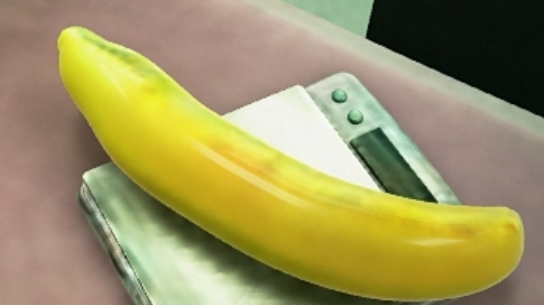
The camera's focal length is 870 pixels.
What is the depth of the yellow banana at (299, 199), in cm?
29.8
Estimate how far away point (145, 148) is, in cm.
29.2
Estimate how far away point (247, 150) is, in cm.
28.7
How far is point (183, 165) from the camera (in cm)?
28.6
